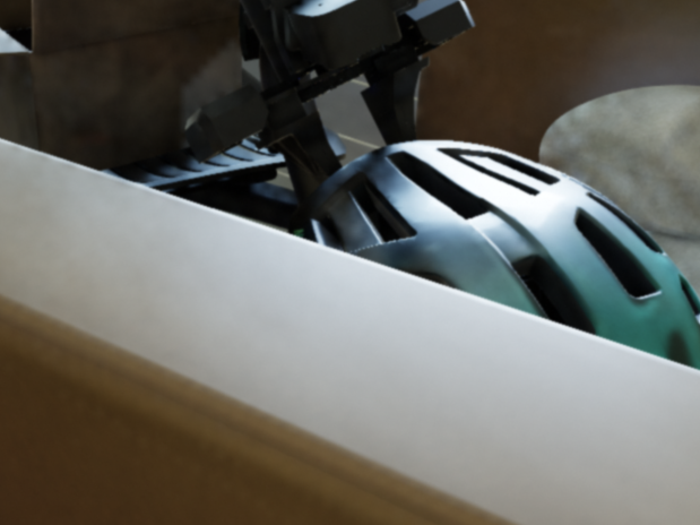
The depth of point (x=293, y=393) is 11.1 inches.
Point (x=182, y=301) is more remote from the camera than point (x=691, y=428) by 1.9 inches.
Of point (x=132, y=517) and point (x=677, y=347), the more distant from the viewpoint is point (x=677, y=347).
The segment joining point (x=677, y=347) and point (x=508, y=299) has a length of 3.2 inches.
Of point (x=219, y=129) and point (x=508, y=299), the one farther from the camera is point (x=219, y=129).
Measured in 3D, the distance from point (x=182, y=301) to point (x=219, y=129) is 9.7 inches.
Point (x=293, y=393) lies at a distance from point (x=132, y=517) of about 3.2 inches.
